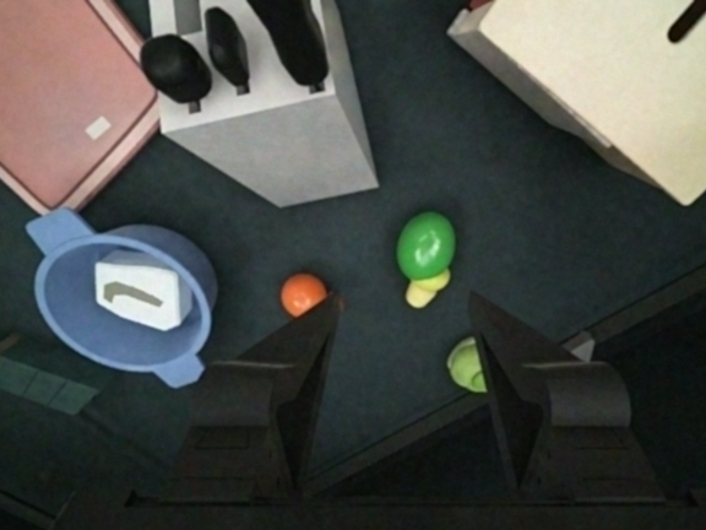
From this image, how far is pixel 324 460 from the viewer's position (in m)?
0.441

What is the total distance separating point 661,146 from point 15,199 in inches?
16.69

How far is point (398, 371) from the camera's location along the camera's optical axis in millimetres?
376

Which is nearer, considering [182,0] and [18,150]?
[182,0]

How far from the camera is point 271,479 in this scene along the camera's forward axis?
4.02 inches

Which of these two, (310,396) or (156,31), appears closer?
(310,396)

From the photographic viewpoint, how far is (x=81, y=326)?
0.328 metres

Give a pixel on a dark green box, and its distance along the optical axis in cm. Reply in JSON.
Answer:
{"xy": [37, 364], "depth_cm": 36.6}

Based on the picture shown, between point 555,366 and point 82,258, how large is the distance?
0.335 meters

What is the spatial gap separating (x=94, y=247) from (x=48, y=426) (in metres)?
0.237

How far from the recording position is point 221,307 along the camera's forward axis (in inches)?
14.01

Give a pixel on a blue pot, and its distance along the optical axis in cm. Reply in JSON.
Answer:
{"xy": [55, 277], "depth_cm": 30.5}

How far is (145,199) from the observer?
12.41 inches

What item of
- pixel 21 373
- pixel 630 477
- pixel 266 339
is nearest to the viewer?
pixel 630 477

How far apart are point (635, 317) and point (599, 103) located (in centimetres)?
23.0

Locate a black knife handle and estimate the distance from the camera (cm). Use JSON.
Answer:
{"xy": [226, 30], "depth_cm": 15.8}

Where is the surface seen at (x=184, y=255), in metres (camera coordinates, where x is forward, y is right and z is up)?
(0.301, -0.118, 0.006)

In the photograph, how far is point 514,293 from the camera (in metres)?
0.328

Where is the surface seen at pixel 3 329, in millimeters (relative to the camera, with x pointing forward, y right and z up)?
(383, -300, -56)

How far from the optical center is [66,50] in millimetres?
264
